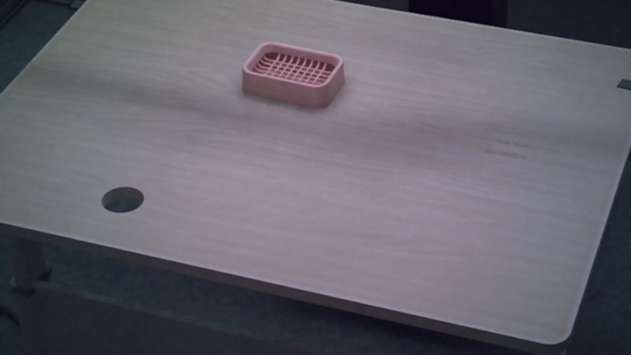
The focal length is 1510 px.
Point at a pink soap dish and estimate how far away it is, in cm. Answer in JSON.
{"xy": [297, 86], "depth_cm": 191.5}
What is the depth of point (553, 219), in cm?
173.5
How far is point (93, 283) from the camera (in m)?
2.605
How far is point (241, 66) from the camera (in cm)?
200.6
